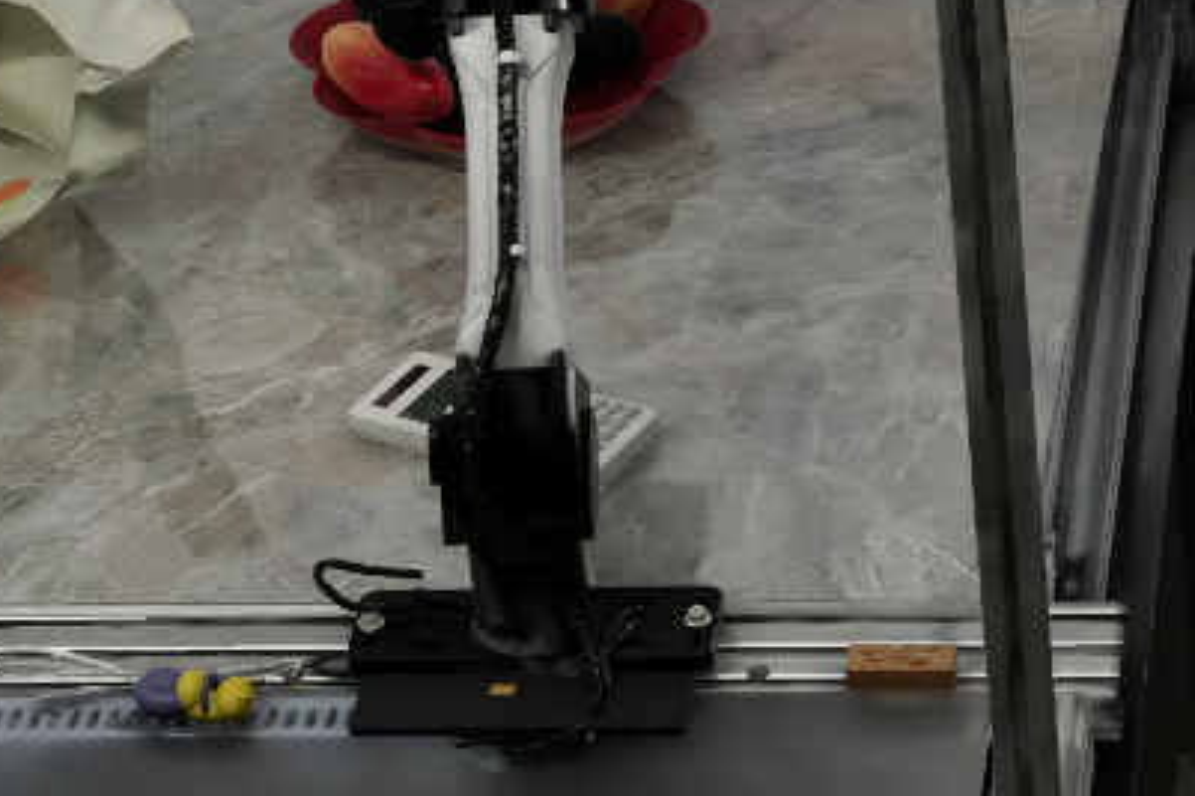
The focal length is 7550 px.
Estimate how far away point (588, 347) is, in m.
4.370
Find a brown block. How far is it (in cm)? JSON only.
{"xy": [895, 666], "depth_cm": 402.4}
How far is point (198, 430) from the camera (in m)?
4.350
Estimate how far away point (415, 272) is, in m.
4.468
